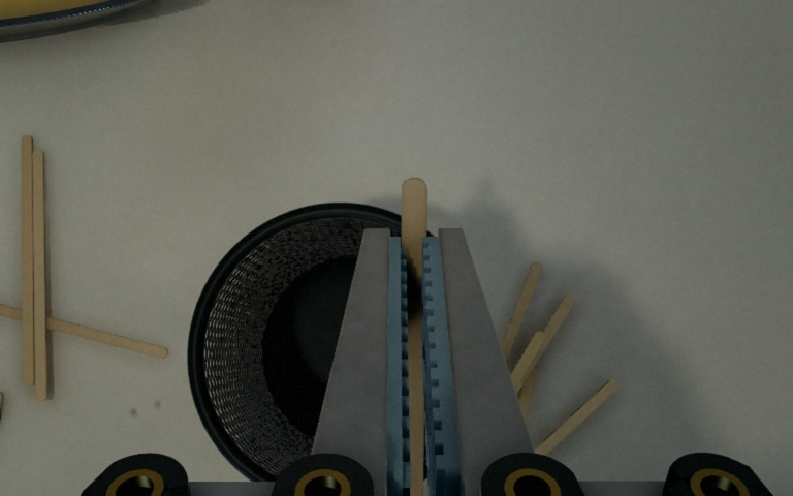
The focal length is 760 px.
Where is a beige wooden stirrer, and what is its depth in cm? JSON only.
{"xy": [40, 304], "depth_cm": 32.4}
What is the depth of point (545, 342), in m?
0.319
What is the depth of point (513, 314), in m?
0.323
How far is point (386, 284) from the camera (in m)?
0.127
